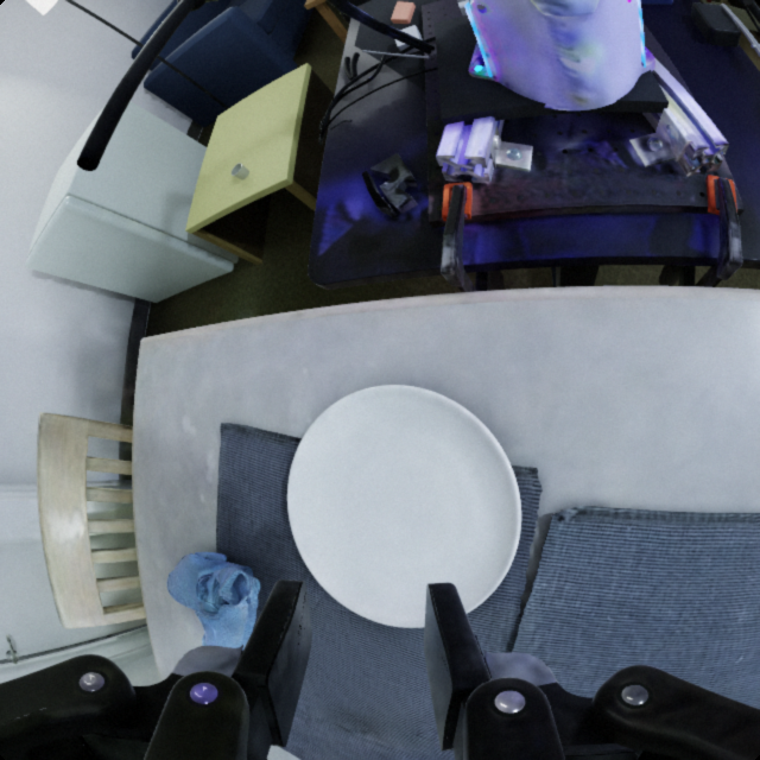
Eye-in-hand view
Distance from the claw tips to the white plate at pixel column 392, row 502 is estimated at 8 inches.
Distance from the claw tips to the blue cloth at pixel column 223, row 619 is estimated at 13 inches.
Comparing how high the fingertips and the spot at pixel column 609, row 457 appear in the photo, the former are lower.
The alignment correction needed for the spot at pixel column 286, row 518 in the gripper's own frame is 3 inches to the left and 3 inches down.
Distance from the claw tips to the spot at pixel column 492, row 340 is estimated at 9 inches.
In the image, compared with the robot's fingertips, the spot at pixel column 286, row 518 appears higher.
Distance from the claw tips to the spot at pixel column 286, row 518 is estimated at 11 inches.
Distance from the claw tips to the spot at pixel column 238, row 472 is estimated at 13 inches.
